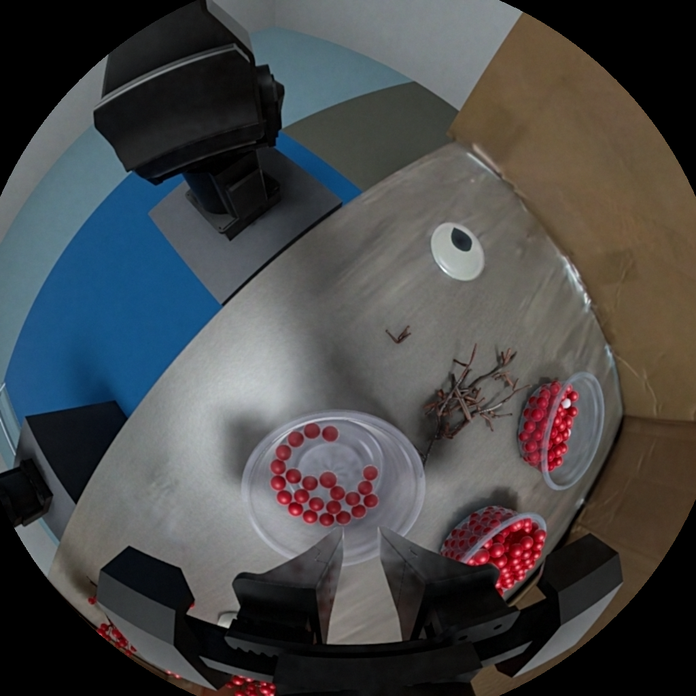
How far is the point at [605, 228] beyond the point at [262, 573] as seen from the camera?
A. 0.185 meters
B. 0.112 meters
B.
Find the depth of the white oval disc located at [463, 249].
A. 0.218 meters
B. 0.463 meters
A.
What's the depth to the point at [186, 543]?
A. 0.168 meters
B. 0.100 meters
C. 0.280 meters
A.
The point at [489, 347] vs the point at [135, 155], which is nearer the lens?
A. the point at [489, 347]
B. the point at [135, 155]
B.
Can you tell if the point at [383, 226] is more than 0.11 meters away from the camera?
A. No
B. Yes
B.
